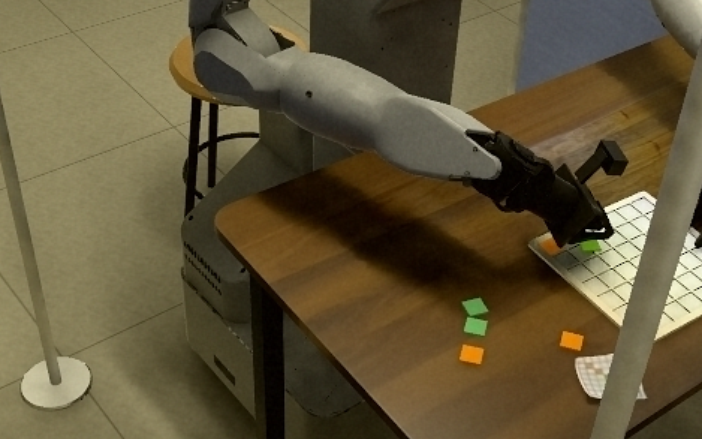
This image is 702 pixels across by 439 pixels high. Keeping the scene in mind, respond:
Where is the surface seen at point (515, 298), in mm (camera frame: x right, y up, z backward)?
(213, -103, -1338)

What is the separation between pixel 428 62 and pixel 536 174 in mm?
398

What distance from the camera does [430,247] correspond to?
4.622 ft

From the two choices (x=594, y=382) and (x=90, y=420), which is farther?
(x=90, y=420)

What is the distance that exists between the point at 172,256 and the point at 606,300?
1.361 meters

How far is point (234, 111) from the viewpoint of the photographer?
9.638ft

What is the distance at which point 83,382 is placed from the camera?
2.163 meters

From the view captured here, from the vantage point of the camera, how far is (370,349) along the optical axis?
1.264 m

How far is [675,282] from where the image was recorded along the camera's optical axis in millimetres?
1366

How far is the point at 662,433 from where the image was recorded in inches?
82.89

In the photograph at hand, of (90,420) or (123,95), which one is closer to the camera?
(90,420)

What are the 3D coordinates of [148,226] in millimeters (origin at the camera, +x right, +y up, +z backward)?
(-483, -18, -2553)

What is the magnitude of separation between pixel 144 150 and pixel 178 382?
0.815 meters

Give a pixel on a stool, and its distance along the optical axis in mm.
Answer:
(177, 59), 2255 mm

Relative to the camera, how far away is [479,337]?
4.211 ft

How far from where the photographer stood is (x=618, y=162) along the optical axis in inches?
50.51

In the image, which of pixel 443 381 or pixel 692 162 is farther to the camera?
pixel 443 381

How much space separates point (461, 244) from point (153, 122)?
5.412 ft
